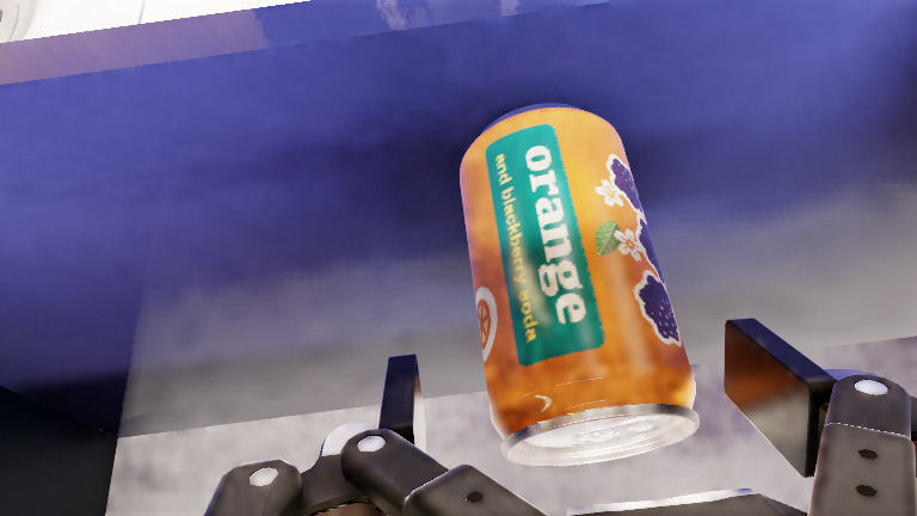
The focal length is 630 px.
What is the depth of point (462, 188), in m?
0.211
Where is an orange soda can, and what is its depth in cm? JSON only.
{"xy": [616, 379], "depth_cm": 15.3}
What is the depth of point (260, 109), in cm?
19.5
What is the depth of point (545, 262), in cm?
17.1
